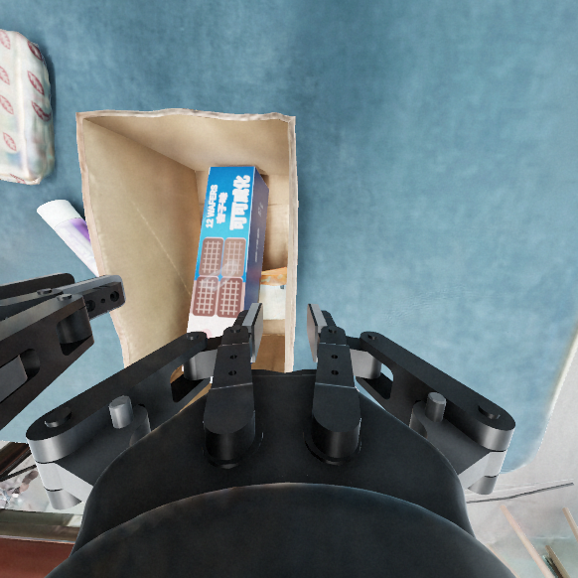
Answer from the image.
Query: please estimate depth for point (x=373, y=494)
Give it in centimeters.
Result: It's about 2.7 cm away.
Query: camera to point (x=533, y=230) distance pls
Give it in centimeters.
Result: I'd estimate 27.6 cm.
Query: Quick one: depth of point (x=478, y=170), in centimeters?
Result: 26.0 cm from the camera.
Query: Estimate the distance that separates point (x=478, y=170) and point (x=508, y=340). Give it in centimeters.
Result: Around 24.7 cm, point to point.
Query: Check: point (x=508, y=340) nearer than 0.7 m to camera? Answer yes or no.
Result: yes
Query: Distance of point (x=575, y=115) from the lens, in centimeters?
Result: The depth is 23.6 cm.
